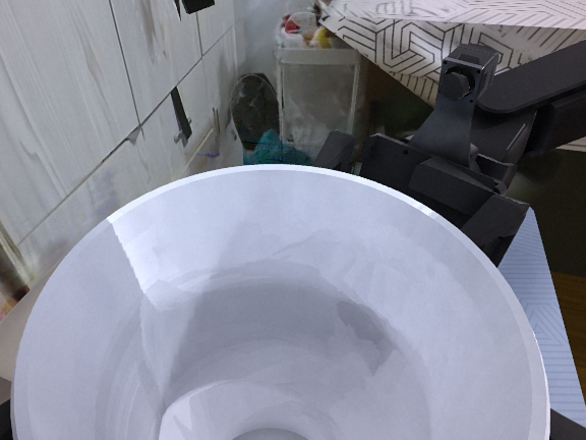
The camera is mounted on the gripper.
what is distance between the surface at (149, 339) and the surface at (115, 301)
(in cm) approximately 2.1 cm
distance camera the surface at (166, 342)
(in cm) approximately 11.9 cm
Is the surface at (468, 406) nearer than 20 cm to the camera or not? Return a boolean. true
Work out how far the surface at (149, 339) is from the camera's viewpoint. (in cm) approximately 11.1 cm
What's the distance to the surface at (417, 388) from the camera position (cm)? approximately 11.0 cm
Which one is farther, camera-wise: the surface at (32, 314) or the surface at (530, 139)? the surface at (530, 139)
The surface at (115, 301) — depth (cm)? approximately 9.5 cm
